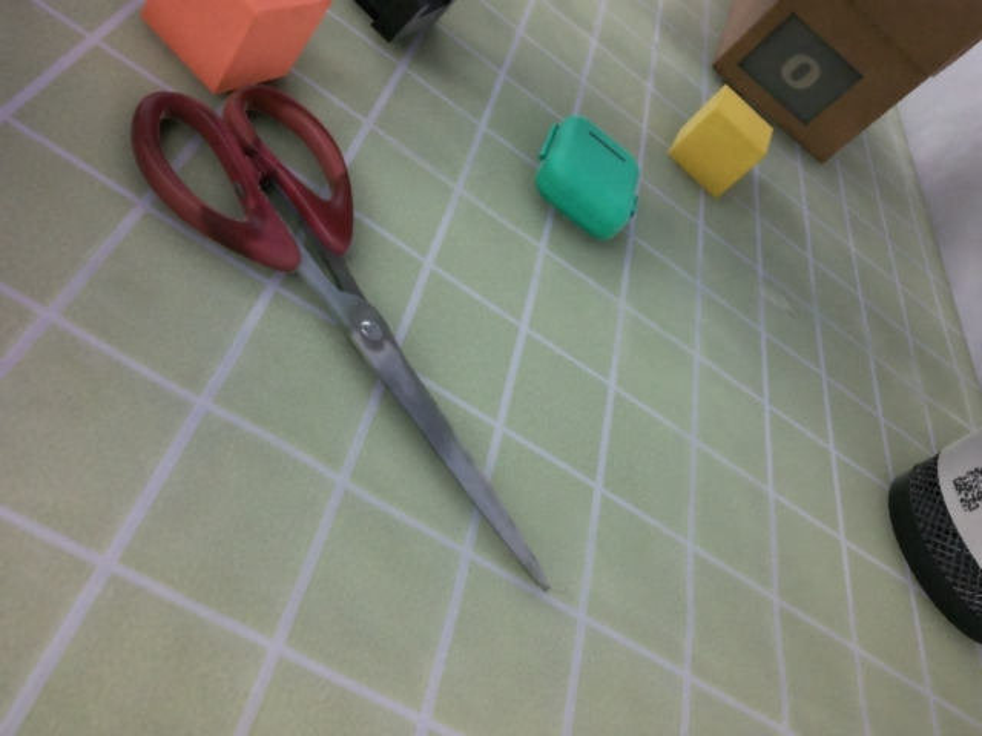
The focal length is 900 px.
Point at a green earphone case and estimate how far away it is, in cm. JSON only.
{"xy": [608, 197], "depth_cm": 34.9}
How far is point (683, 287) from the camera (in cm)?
38.7
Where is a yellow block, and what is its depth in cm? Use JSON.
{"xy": [726, 123], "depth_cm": 43.1}
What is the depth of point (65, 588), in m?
0.177
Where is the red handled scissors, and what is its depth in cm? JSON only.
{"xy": [378, 341], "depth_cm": 25.5}
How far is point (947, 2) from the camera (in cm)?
49.7
